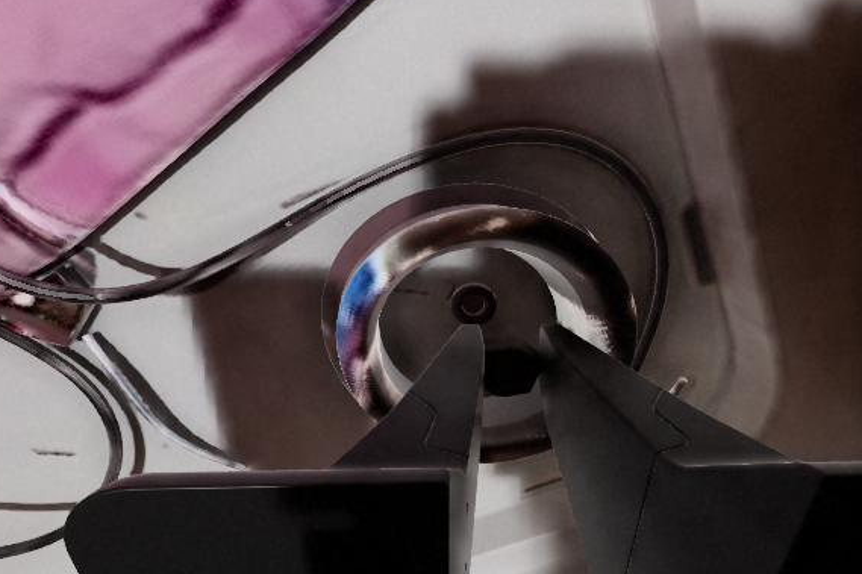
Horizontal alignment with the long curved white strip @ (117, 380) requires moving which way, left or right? left
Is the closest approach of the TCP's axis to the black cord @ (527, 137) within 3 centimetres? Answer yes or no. no
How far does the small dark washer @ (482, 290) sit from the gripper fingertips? 2.1 centimetres
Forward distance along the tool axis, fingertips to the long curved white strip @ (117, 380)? 1.6 centimetres
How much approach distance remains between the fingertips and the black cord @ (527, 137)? 1.9 centimetres
